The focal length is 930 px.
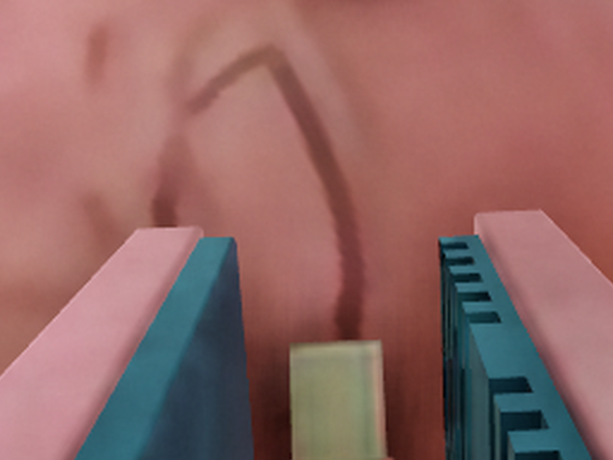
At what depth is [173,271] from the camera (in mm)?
68

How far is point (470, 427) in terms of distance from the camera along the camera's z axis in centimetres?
6.1

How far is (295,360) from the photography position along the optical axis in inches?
3.96

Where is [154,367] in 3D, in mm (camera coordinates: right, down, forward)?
(-9, 8, 52)

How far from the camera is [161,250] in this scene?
0.073m

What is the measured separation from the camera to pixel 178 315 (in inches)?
2.38

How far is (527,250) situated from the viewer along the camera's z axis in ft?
0.220

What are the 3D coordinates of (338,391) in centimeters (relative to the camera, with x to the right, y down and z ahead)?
(0.3, 1.7, 9.9)

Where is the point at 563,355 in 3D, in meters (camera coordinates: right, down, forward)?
(0.014, 0.007, 0.049)

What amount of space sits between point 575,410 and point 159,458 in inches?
0.80

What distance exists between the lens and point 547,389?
48 mm

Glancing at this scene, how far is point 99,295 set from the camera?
0.063m

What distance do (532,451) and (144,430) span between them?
1.8 centimetres

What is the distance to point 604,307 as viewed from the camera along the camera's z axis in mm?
55
